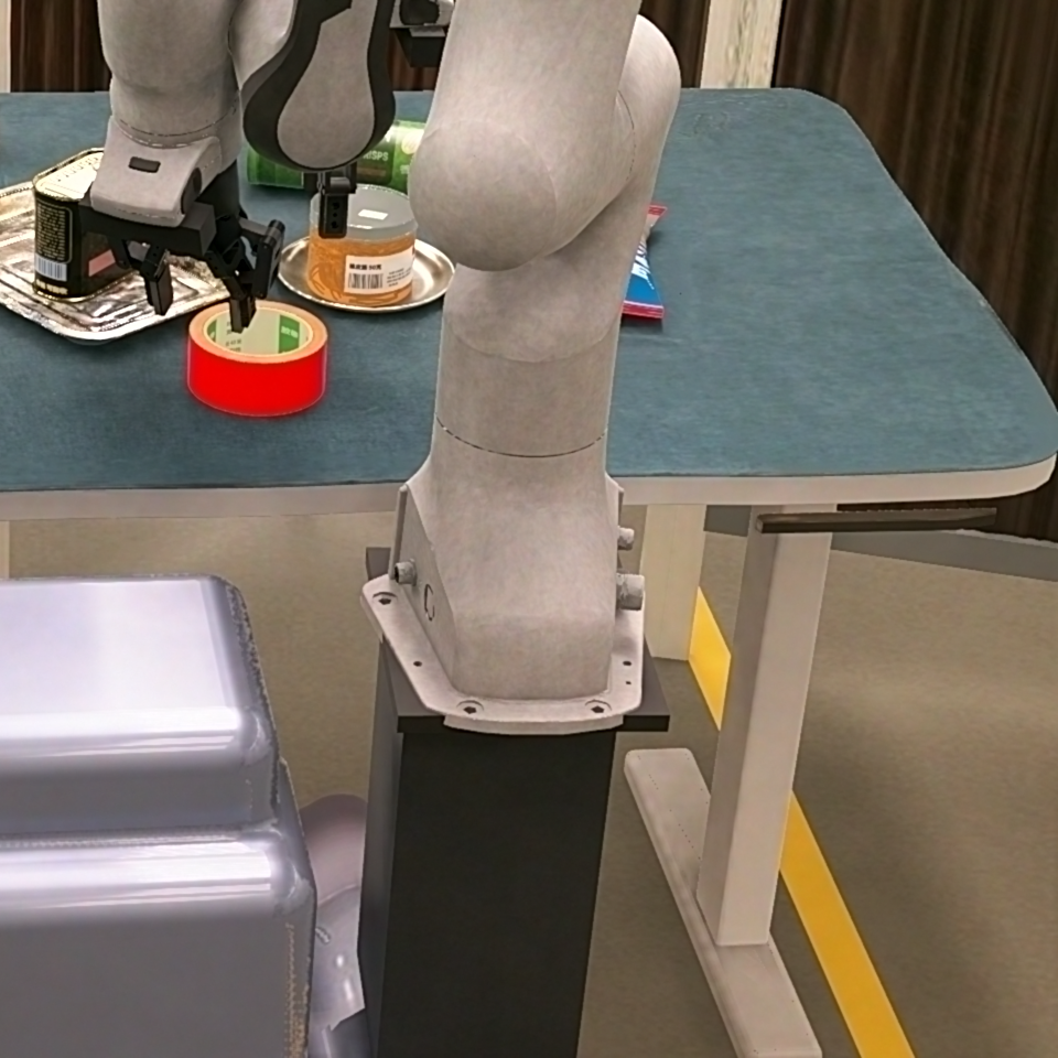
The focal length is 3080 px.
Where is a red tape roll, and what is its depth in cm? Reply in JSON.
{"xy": [248, 385], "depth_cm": 222.7}
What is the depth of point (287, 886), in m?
1.841
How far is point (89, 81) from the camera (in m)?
3.014
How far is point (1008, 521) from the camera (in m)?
3.191
